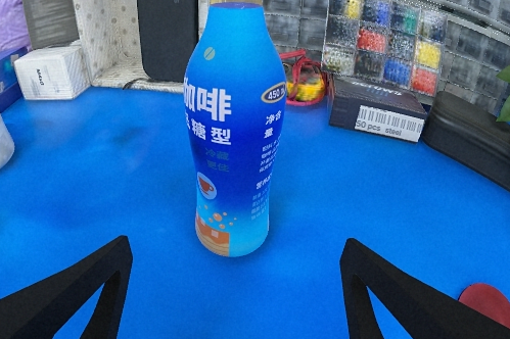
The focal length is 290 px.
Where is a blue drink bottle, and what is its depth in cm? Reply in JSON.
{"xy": [228, 200], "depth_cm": 19.0}
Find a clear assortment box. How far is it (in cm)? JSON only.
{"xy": [383, 32], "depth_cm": 34.2}
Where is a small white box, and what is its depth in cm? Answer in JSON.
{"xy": [66, 82], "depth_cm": 45.6}
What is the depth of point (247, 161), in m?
0.17
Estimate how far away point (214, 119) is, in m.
0.15
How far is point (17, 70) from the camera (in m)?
0.46
